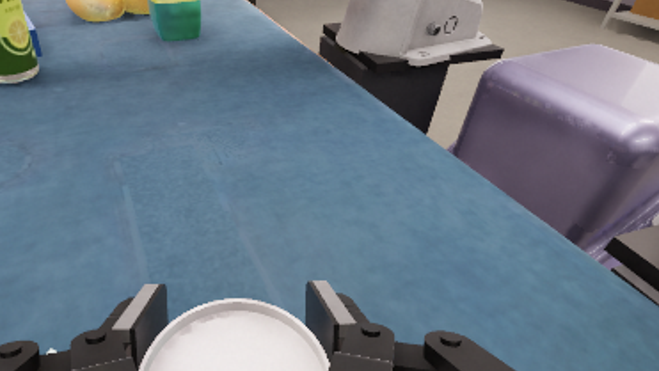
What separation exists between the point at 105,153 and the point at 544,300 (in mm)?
366

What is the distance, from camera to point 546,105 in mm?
507

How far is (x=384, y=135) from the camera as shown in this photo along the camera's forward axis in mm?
436

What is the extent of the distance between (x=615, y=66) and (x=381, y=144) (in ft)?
1.091

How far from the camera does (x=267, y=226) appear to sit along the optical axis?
0.307 metres

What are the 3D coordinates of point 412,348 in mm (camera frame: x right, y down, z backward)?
(20, 44, -113)

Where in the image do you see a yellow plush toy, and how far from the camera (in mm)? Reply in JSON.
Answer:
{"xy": [95, 0], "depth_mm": 602}

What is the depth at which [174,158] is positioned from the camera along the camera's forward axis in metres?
0.359

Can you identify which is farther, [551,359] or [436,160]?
[436,160]

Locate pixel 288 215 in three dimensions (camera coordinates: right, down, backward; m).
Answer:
(-0.038, 0.025, -0.320)

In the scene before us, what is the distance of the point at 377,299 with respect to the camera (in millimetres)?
270

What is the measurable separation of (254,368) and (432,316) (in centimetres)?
17.5

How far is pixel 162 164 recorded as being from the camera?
350 mm

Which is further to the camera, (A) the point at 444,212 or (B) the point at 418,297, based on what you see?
(A) the point at 444,212

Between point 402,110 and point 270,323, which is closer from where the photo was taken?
point 270,323

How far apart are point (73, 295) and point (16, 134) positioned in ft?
0.761

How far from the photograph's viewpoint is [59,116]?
1.287 feet

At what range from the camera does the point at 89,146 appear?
0.357 metres
